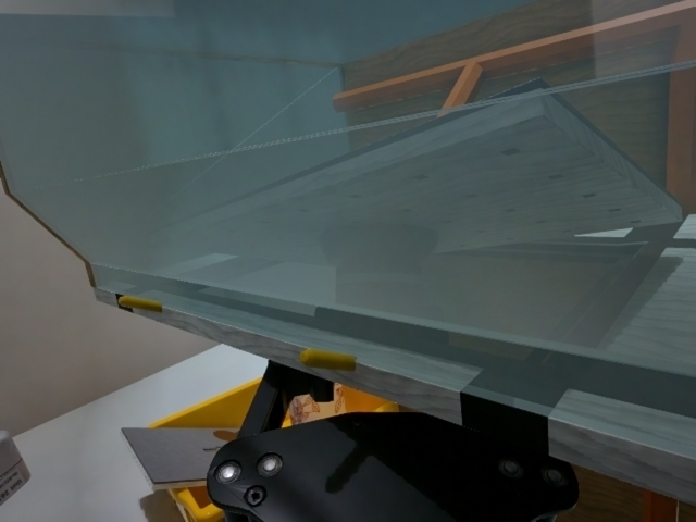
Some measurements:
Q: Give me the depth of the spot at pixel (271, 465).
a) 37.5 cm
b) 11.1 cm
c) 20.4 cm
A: b
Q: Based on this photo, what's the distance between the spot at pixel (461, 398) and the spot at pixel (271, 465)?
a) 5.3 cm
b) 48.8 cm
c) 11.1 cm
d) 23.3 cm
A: a
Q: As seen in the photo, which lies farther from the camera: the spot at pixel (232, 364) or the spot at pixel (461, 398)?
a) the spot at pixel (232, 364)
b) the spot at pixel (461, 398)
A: a
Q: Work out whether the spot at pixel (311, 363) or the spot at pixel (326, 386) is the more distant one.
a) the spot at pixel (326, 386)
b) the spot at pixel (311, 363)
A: a
